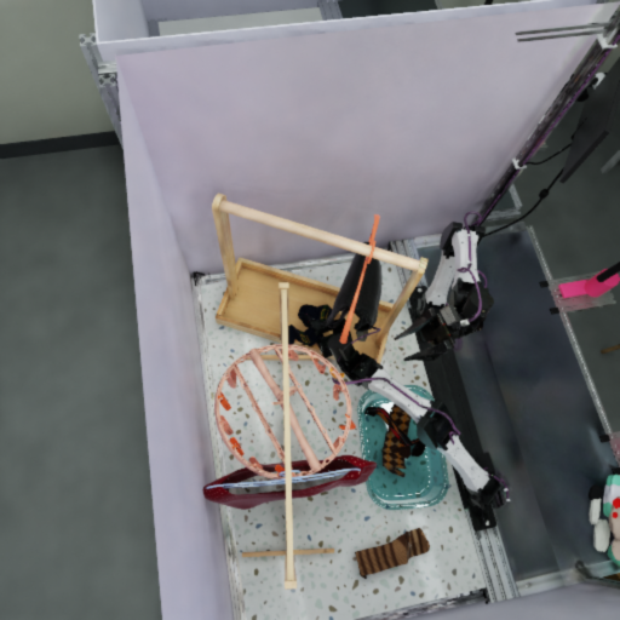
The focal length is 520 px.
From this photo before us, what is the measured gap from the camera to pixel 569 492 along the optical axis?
1647 mm

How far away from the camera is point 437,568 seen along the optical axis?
1.548 metres

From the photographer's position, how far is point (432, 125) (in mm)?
1344

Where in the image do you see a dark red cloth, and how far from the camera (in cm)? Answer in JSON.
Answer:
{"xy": [252, 499], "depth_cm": 129.1}

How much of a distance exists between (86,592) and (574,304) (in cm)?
222.5

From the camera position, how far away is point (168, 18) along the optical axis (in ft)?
7.434

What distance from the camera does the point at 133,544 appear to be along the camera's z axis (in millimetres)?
2214

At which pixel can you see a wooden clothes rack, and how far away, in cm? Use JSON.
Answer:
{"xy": [259, 302], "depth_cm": 180.1}

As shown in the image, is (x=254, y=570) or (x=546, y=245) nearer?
(x=254, y=570)

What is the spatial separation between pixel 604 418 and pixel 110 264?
2278 mm

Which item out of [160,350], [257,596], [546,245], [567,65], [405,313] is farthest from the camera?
[546,245]

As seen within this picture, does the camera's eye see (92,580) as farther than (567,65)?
Yes

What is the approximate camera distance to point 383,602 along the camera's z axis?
150.6 centimetres

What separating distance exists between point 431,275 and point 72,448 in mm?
1736

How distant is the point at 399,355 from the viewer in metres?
1.774

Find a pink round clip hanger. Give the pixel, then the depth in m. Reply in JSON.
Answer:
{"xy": [234, 449], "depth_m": 1.174}

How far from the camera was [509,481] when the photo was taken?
5.401 ft

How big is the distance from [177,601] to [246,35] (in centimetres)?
99.6

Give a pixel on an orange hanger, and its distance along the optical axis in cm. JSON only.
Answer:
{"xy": [344, 340], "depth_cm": 137.1}

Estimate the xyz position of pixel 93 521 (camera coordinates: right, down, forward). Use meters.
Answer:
(-0.926, 0.905, 2.235)

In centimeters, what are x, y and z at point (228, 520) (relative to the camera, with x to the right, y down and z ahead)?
(-24.7, 63.5, 157.7)
